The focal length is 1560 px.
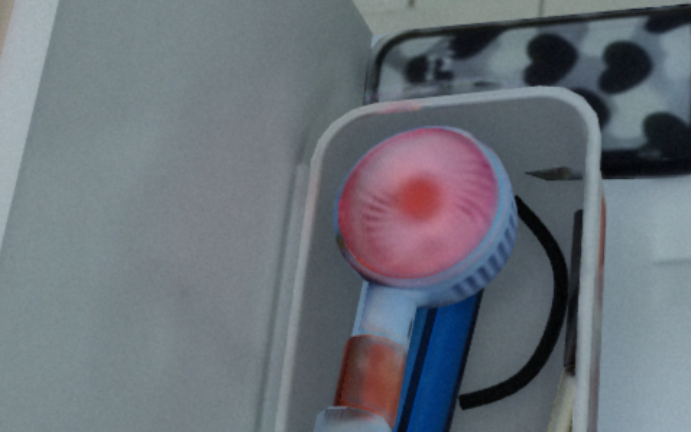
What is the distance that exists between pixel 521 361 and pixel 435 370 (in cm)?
3.4

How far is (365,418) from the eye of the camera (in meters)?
0.560

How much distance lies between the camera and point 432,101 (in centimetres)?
60.7

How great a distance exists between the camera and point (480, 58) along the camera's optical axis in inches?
26.73

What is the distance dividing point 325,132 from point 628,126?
0.411ft

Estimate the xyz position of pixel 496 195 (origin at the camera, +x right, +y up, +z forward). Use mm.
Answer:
(57, 8, 583)

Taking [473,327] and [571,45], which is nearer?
[473,327]

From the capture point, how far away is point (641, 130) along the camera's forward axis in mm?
634

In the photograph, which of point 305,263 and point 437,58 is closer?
point 305,263

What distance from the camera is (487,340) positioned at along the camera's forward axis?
0.613 m

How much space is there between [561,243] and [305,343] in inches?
4.53

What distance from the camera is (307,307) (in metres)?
0.587

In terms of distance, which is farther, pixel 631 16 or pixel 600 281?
pixel 631 16

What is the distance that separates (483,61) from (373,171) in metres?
0.102

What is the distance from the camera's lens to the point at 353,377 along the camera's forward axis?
572 millimetres

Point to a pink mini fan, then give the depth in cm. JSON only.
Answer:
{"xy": [404, 208], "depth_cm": 58.9}

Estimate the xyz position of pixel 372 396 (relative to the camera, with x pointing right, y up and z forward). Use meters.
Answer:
(0.010, -0.066, 0.567)

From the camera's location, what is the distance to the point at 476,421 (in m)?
0.599
